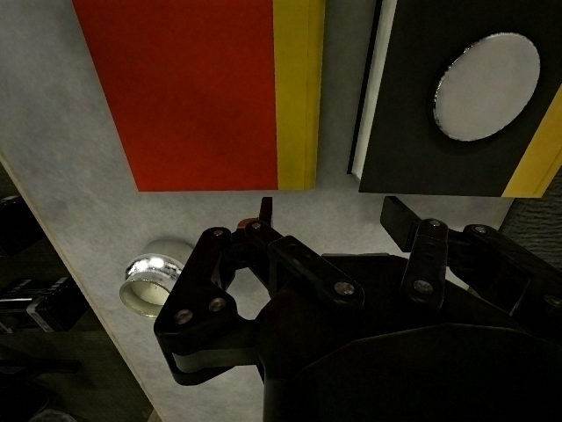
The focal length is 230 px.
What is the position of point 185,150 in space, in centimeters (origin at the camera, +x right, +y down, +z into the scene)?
(-7.9, -5.0, 19.0)

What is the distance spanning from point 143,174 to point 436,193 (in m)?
0.257

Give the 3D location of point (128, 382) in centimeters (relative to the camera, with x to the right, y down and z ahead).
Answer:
(-90.4, 101.9, 136.0)

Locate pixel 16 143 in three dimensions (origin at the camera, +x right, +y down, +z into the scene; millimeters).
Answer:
(-271, -69, 235)

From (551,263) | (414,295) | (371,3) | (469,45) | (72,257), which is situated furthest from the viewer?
(551,263)

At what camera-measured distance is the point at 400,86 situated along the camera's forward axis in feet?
0.527

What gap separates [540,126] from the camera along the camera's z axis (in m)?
0.171

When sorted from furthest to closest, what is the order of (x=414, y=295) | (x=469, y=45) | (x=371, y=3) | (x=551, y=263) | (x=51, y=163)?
(x=551, y=263), (x=51, y=163), (x=371, y=3), (x=469, y=45), (x=414, y=295)

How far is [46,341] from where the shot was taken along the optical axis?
1181 mm

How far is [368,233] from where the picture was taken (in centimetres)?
27.4

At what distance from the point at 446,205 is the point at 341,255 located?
22.1cm

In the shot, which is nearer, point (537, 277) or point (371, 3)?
point (537, 277)

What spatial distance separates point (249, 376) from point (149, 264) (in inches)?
13.04

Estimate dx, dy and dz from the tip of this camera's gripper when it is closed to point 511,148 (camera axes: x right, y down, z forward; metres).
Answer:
(0.147, -0.042, 0.007)

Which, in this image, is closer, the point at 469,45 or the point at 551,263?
the point at 469,45

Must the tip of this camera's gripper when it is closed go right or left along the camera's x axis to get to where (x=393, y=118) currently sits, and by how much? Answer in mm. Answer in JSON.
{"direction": "right", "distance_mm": 51}

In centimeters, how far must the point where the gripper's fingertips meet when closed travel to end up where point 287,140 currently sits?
5.9

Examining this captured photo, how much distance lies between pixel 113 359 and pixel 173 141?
1.586m

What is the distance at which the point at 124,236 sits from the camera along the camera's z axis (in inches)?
11.31

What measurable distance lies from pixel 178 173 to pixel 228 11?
12.2 cm

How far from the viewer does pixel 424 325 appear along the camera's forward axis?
6.8cm

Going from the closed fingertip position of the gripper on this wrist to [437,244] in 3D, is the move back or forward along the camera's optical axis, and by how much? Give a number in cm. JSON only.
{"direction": "back", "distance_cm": 7.8}

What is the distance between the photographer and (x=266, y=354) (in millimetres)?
63

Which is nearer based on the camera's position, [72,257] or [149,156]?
[149,156]

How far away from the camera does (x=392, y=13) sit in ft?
0.512

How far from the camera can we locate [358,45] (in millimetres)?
187

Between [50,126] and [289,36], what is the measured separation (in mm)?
246
